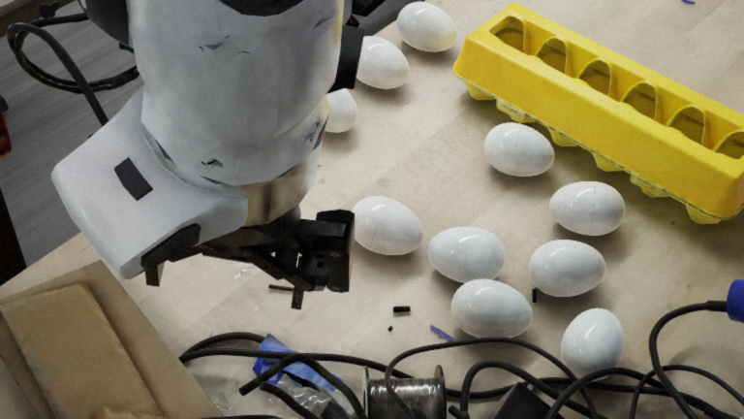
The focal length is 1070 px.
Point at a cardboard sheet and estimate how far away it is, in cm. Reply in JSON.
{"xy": [92, 370], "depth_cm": 75.0}
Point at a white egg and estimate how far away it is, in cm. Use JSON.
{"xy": [534, 155], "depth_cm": 92.0}
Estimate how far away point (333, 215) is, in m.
0.61
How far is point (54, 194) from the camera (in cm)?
216.1
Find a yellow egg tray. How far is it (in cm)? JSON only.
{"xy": [689, 133], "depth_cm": 96.9}
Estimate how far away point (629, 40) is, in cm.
109.2
